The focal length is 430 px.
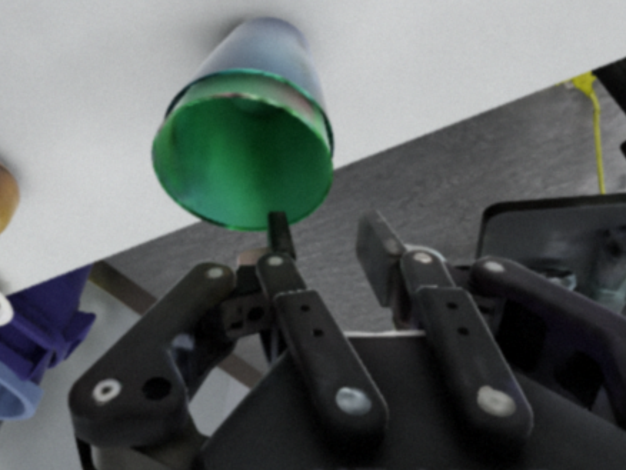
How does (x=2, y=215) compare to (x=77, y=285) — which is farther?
(x=77, y=285)

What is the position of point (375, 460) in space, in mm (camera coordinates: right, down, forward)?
(9, 38, 79)

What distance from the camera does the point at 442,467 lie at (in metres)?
0.079

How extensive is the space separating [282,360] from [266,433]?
0.069 ft

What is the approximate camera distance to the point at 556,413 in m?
0.093

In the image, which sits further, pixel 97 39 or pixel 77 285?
pixel 77 285

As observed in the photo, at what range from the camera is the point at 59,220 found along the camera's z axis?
368mm

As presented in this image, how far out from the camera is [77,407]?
7.8 cm

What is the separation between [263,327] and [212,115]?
0.142 metres

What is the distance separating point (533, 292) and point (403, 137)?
18.1 cm

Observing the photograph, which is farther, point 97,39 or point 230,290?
point 97,39

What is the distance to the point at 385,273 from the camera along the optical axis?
0.492ft

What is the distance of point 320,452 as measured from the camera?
78 mm

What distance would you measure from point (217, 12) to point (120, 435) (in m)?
0.216

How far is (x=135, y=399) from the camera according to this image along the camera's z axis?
0.080 m

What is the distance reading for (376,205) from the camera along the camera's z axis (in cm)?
161.2

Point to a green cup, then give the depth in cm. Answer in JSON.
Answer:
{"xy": [217, 169], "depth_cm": 22.4}

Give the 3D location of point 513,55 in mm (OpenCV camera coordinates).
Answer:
(102, -96, 246)
